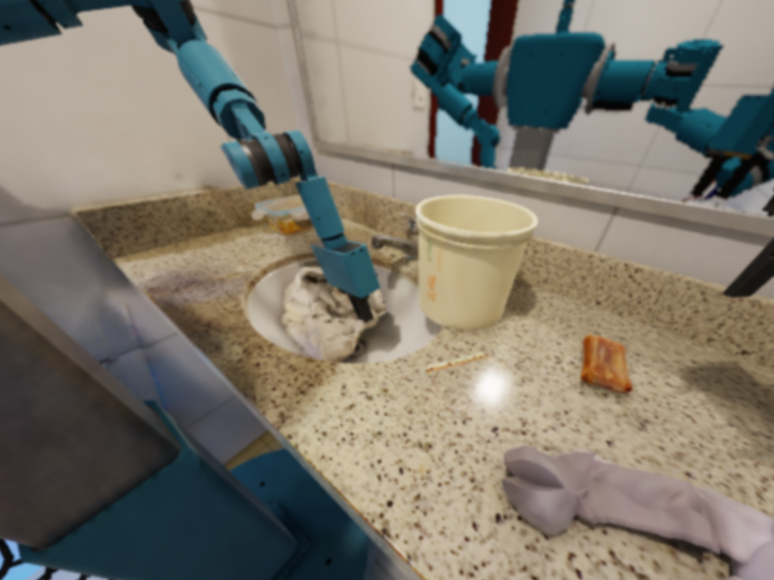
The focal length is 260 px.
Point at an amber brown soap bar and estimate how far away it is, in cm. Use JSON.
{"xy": [611, 359], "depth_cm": 40.0}
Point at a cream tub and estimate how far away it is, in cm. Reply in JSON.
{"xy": [455, 284], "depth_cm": 41.6}
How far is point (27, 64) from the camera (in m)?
0.453
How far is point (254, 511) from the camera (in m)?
0.497
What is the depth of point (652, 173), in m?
0.423
